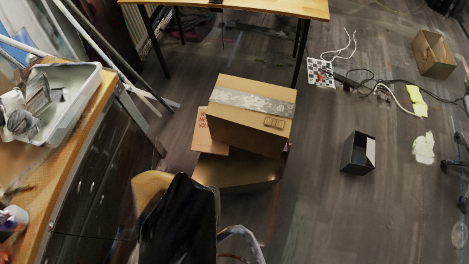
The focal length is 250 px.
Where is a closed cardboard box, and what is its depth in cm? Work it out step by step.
Pixel: (244, 124)
Endpoints: (207, 106), (291, 125)
Span in the image = √((291 − 207)² + (125 − 106)²) = 86 px
Physical span ≈ 32.7 cm
Depth = focal length × physical span ÷ span in the image = 250 × 32.7 ÷ 86 = 95.1 cm
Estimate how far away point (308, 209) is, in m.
1.43
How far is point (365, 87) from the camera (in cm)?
189.7
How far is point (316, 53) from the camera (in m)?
2.13
